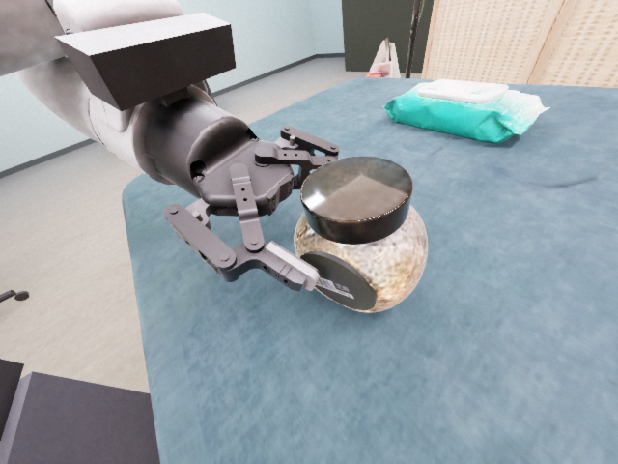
1. I'm trying to figure out if the point at (99,392) or the point at (98,59) is closer to the camera. Which?
the point at (98,59)
2. I'd like the distance from the camera to the point at (568,36). Answer in cm.
65.7 centimeters
3. Tell me if the point at (371,210) is nearer to the camera than 20 centimeters. Write 1 for yes and 0 for no.
1
4. If you measured straight from the point at (265,255) to the point at (371,210) with a ruler, what would you get? Answer in cm.
6.9 centimeters
